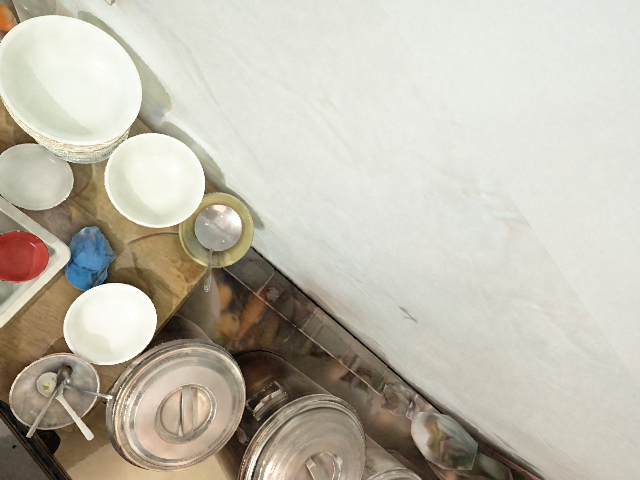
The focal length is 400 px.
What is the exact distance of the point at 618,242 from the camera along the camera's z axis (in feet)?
1.085

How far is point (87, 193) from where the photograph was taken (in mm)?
846

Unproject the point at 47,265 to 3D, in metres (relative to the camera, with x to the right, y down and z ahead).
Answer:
(-0.525, 0.049, 0.773)

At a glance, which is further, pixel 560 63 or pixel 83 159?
pixel 83 159

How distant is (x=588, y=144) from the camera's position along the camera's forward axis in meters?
0.272

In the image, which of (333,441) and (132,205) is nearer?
(132,205)

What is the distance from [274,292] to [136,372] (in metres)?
0.643

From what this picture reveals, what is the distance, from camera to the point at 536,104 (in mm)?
271

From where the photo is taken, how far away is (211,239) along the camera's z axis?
96.2 cm

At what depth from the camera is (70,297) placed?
844mm

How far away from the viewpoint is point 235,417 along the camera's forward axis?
1.006m

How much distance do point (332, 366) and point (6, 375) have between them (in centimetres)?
117.8

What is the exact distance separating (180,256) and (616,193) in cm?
85.8

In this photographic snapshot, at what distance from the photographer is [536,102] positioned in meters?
0.270

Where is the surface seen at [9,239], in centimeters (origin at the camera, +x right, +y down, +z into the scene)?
(-57.8, -0.1, 74.6)

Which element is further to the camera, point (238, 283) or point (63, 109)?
point (238, 283)

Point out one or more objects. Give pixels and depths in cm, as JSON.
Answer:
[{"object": "yellow bowl", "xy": [189, 232], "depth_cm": 93.6}, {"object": "metal bowl", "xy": [25, 405], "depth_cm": 77.9}, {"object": "round metal lid", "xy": [194, 403], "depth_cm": 95.3}]

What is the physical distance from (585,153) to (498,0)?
4.85 inches
